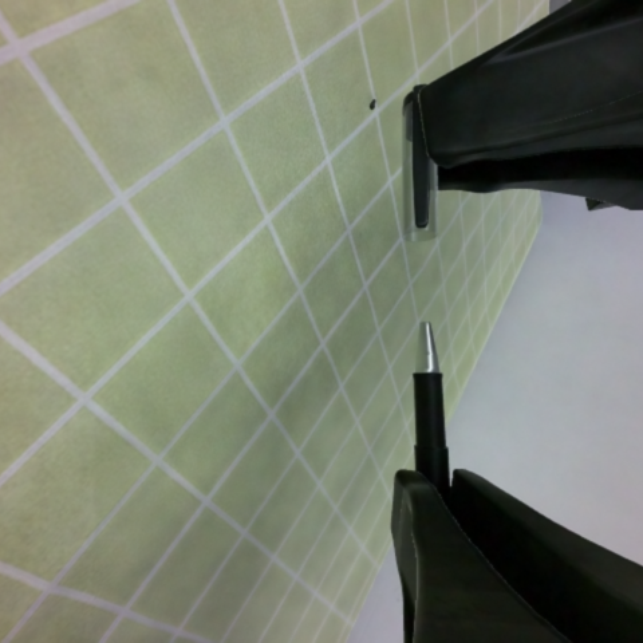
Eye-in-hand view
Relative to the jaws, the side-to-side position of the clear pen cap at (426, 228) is 3 mm left.
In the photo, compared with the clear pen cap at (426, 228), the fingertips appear lower.
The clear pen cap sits 107 mm from the camera.
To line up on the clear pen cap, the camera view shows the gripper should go up.
